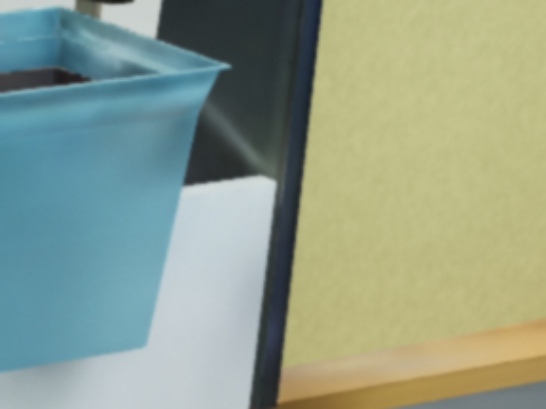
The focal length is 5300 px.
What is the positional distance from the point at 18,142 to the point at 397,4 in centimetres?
28.9

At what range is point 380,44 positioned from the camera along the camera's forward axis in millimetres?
2252

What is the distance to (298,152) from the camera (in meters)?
2.183

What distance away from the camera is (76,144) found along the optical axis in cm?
203.6

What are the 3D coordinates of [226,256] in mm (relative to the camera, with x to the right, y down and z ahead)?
(-19, 21, 2173)

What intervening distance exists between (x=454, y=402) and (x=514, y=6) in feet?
0.573

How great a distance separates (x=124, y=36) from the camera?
2.113 metres

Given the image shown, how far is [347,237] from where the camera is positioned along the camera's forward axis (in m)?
2.275

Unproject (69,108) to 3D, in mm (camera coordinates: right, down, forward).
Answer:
(-78, -37, 2023)

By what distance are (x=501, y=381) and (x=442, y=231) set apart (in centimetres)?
7.0

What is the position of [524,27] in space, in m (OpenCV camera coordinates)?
(0.110, -0.078, 2.316)

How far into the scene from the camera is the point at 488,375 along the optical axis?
7.583 feet

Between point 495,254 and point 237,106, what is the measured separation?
7.95 inches

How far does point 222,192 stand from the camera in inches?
85.07

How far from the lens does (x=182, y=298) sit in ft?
7.089

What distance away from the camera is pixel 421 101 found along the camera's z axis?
2.282 m
